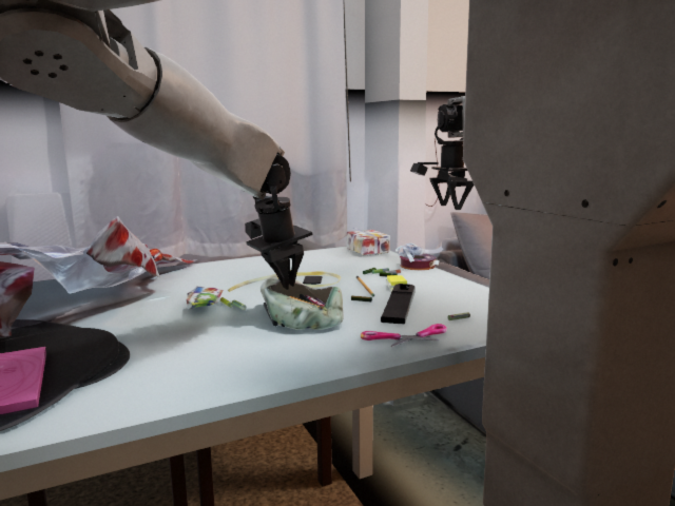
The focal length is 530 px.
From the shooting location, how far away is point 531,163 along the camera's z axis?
56.4 cm

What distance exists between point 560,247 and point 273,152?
46.7 centimetres

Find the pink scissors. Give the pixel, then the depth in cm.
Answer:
(440,327), 92.0 cm

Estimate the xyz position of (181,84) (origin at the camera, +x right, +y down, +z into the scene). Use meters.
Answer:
(-0.184, -0.199, 0.621)

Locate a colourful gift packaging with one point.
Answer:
(204, 297)

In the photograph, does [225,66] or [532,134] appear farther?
[225,66]

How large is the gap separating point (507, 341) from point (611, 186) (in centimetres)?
22.5

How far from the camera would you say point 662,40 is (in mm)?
427

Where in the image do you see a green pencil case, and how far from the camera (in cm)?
(294, 316), 90.3 cm

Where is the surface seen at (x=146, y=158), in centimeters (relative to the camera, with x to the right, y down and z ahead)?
(-57.4, -28.3, 157.7)

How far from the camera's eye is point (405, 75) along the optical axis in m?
1.85

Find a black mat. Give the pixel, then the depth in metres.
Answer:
[87,348], 0.842 metres

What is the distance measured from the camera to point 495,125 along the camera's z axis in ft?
1.99

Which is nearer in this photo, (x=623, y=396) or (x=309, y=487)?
(x=623, y=396)

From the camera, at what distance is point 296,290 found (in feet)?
3.53

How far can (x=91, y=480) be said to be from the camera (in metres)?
1.70

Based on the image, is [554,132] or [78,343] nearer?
[554,132]

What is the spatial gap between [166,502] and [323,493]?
1.564 feet

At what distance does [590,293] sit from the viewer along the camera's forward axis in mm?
516

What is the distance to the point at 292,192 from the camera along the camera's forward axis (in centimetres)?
189.2

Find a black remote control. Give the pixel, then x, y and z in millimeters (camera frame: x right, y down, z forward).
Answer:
(400, 303), at (122, 97, 1023)

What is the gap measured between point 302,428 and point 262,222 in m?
1.28

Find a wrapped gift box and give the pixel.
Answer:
(369, 239)
